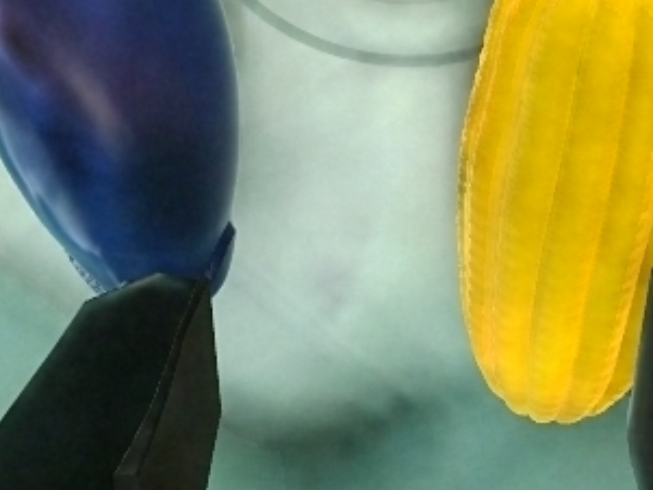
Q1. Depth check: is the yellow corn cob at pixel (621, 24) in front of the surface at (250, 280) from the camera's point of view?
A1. Yes

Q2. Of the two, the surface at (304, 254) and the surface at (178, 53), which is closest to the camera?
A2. surface at (178, 53)

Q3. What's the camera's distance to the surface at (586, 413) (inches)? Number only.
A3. 7

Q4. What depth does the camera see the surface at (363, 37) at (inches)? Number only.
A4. 6

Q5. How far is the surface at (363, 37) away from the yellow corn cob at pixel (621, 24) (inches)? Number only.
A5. 2

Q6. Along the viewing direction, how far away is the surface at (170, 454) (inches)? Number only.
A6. 4

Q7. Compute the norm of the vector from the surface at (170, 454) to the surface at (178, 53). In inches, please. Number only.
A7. 2

